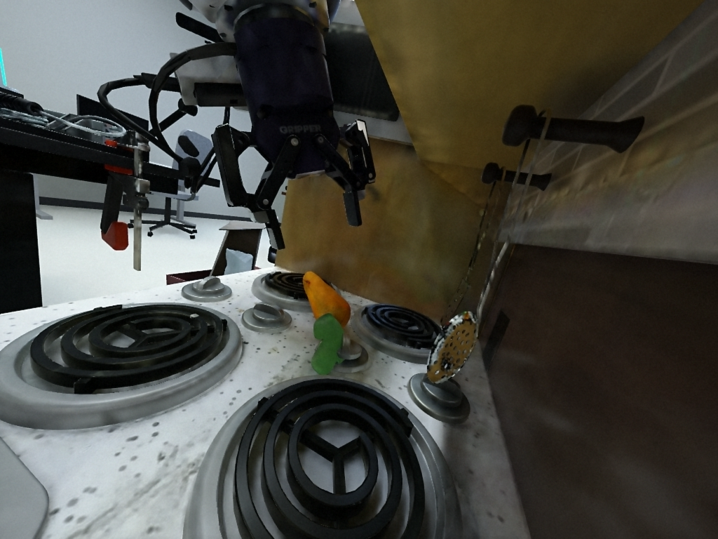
Between the toy carrot seen at (x=339, y=309) and the spot at (x=676, y=233), the one that comes first in depth is the spot at (x=676, y=233).
Between the hob knob seen at (x=211, y=285) and the hanging strainer seen at (x=434, y=349), the one that comes first in depth is the hanging strainer.
Between the spot at (x=613, y=31) and the spot at (x=180, y=168), the one that comes first in depth is the spot at (x=613, y=31).
Between the spot at (x=299, y=295) and the spot at (x=442, y=11), the one that comes first in depth is the spot at (x=442, y=11).
Between the spot at (x=474, y=165) and the spot at (x=643, y=349), the one that comes first in depth is the spot at (x=643, y=349).
A straight line from the toy carrot seen at (x=339, y=309) to the hob knob seen at (x=211, y=285) would be 167 mm long.
